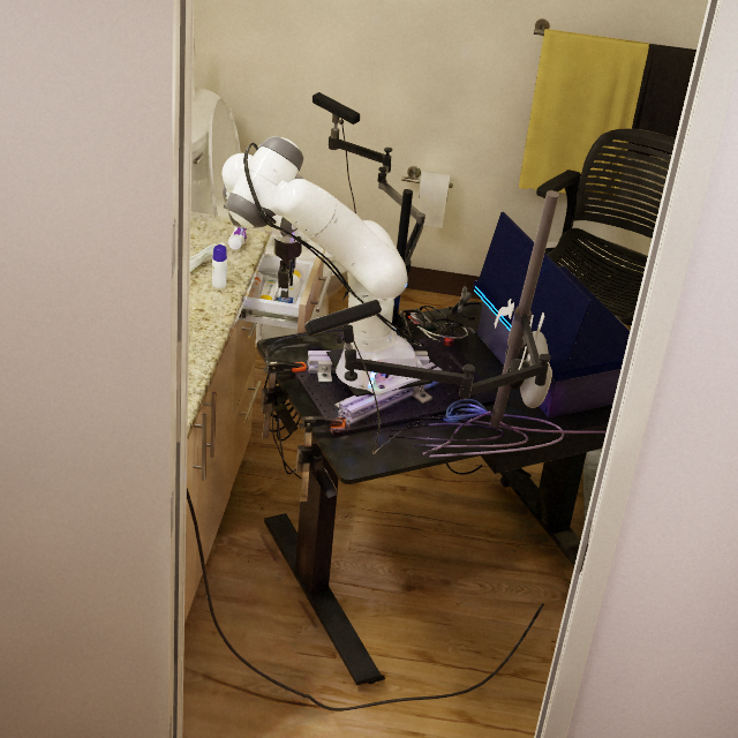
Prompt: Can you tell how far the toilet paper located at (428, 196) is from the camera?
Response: 16 feet.

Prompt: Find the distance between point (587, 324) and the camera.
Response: 12 feet.

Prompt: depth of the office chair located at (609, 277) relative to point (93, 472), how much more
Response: 6 feet.

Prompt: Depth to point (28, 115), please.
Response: 7 feet.

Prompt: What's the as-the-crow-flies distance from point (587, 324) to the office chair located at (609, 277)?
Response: 3 feet.

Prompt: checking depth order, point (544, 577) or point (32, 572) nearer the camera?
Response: Point (32, 572).

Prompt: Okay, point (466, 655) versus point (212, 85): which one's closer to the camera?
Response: Point (466, 655).

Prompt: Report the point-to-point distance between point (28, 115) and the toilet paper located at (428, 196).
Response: 9 feet.

